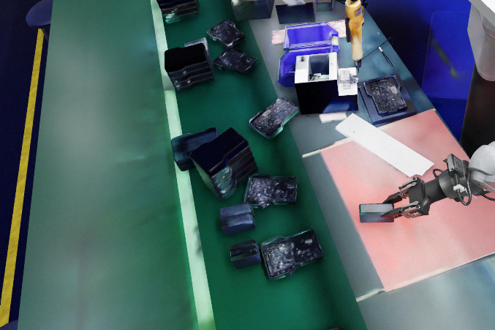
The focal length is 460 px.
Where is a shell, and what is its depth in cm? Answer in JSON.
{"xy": [180, 55], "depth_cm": 156.8}
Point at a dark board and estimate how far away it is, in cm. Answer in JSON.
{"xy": [222, 32], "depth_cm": 177.3}
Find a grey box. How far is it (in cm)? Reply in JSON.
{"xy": [297, 9], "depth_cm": 170.8}
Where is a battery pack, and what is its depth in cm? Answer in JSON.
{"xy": [374, 213], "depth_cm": 112.4}
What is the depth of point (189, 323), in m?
1.11
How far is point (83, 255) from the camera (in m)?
1.29
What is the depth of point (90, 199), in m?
1.41
